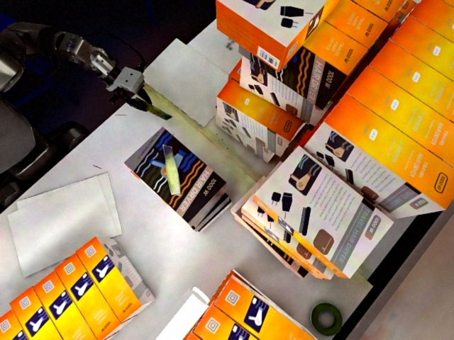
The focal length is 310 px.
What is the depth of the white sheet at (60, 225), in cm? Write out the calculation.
Actual size ≈ 25.3 cm
Endpoints: (15, 246), (107, 205)
Size in pixels = √((107 - 15)² + (246 - 205)²) = 101 px
Depth = focal length × actual size / size in pixels = 310 × 25.3 / 101 = 77.7 cm
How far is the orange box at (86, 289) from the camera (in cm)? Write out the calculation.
Actual size ≈ 19.2 cm
Endpoints: (63, 262), (119, 329)
Size in pixels = √((119 - 63)² + (329 - 262)²) = 87 px
Depth = focal length × actual size / size in pixels = 310 × 19.2 / 87 = 68.4 cm
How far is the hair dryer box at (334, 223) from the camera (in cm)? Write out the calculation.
Actual size ≈ 18.5 cm
Endpoints: (272, 173), (370, 252)
Size in pixels = √((370 - 272)² + (252 - 173)²) = 126 px
Depth = focal length × actual size / size in pixels = 310 × 18.5 / 126 = 45.5 cm
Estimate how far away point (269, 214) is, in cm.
51.3
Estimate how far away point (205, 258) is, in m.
0.779
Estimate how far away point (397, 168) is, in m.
0.394
